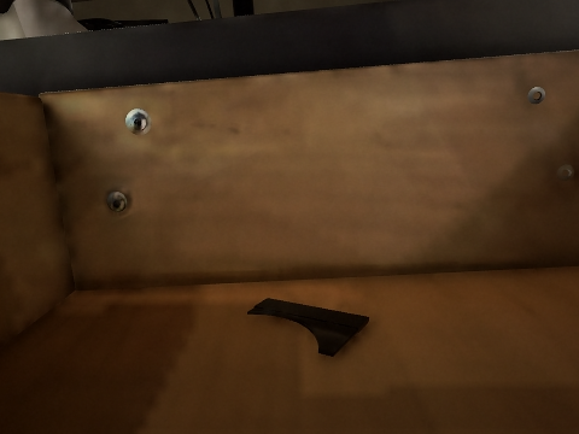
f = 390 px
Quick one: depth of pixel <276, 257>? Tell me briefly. About 17.4 centimetres.
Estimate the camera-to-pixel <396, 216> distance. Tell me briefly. Depth: 17.0 centimetres.
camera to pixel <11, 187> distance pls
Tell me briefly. About 13.7 centimetres.
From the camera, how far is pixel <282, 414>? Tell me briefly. 9.3 centimetres.
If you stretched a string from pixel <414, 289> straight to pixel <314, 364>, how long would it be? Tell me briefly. Just about 6.5 centimetres.
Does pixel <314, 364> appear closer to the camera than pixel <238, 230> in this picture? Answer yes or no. Yes
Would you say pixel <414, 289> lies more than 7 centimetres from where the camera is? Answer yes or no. Yes
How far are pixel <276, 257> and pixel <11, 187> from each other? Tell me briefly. Around 10.9 centimetres.
